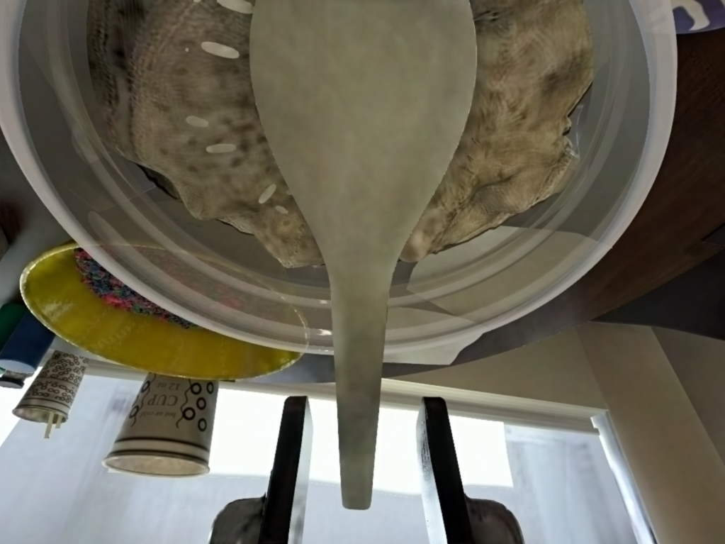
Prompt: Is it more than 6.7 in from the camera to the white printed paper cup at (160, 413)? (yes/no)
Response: yes

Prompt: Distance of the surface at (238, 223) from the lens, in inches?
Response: approx. 4.1 in

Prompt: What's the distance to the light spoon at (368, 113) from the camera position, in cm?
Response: approx. 7.1 cm

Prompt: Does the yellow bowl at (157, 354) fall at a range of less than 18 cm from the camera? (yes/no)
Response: no

